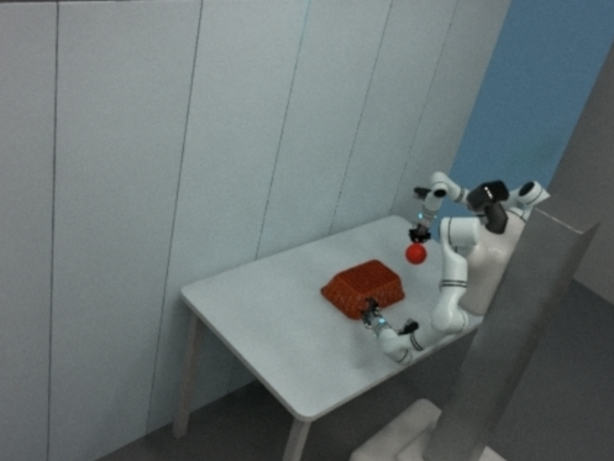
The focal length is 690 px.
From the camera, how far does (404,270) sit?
2.841 metres

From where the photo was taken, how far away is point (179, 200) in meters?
2.223

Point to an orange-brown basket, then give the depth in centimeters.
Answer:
[381,278], 259.2 centimeters

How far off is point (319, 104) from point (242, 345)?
0.874 m

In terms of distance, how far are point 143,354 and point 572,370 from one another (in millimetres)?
2386

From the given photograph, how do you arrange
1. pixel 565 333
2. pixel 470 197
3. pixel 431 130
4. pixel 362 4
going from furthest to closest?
pixel 565 333 > pixel 431 130 > pixel 362 4 > pixel 470 197

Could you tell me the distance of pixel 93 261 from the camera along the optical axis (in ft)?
6.923

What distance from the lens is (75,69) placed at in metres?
1.729

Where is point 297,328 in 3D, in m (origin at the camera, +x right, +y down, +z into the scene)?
(-0.034, 0.337, 2.402)

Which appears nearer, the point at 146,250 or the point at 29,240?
the point at 29,240

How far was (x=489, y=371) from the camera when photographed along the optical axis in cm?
222.5

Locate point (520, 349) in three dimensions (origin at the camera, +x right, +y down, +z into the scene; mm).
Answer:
(659, 365, 2124)

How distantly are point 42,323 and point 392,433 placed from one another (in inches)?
53.24

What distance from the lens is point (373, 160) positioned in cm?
287.2

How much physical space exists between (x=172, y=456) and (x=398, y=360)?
118.9cm

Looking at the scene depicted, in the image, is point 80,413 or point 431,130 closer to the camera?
point 80,413

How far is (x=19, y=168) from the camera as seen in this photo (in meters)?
1.770

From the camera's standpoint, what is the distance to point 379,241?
9.794ft
